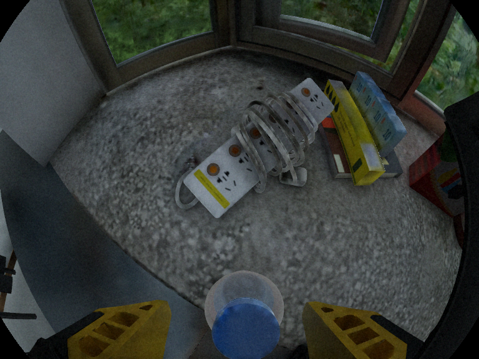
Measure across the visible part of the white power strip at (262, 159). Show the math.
Physical span ≈ 13.8 cm
Edge pixels: (231, 130), (289, 184)
Span in the image = √((289 - 231)² + (184 - 130)²) = 79 px
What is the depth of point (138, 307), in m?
0.066
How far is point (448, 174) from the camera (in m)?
0.226
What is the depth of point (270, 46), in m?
0.467
